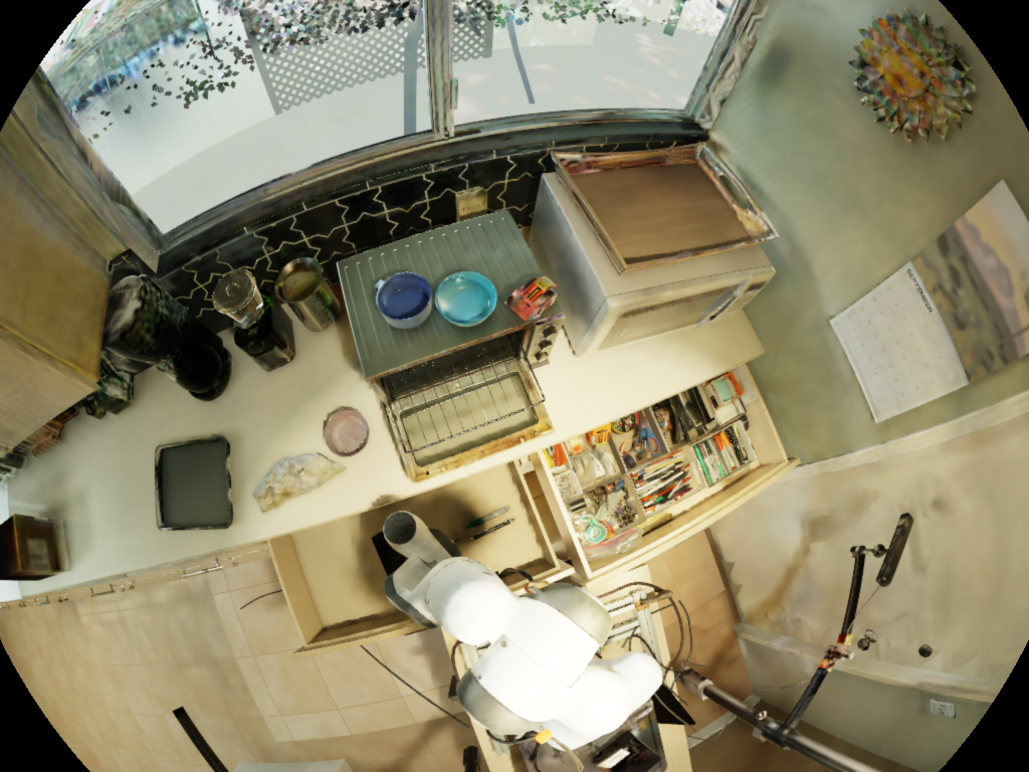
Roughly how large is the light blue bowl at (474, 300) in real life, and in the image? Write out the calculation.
Physical size ≈ 11.3 cm
Edges: (445, 318), (486, 277)
Size in the image = √((486 - 445)² + (318 - 277)²) = 58 px
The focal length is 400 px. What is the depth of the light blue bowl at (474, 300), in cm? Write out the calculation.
Depth = focal length · physical size / size in the image = 400 · 11.3 / 58 = 77.9 cm
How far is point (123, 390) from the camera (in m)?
0.821
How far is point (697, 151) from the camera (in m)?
0.891
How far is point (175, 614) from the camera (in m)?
1.380
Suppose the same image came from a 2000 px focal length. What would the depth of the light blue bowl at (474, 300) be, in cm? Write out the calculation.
Depth = focal length · physical size / size in the image = 2000 · 11.3 / 58 = 389.7 cm
